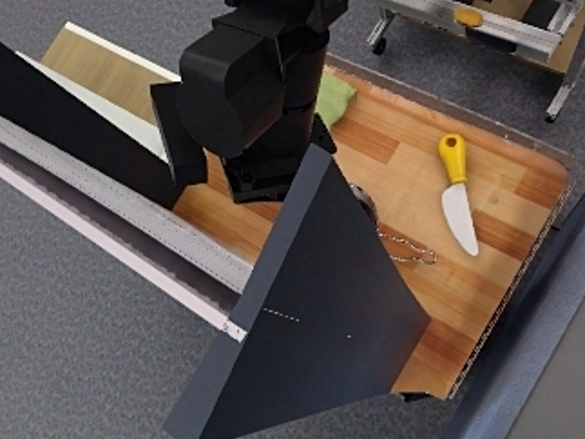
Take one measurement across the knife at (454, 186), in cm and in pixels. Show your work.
Actual size ≈ 12.0 cm
Endpoints: (448, 134), (462, 246)
Apparent size = √((462 − 448)² + (246 − 134)²) = 113 px
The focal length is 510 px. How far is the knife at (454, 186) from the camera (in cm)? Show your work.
Depth = focal length × actual size ÷ apparent size = 510 × 12.0 ÷ 113 = 54.2 cm
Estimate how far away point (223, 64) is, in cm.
30.1
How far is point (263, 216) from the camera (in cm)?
59.5
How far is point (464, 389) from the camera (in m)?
1.05
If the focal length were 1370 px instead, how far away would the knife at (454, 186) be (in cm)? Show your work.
Depth = focal length × actual size ÷ apparent size = 1370 × 12.0 ÷ 113 = 145.5 cm
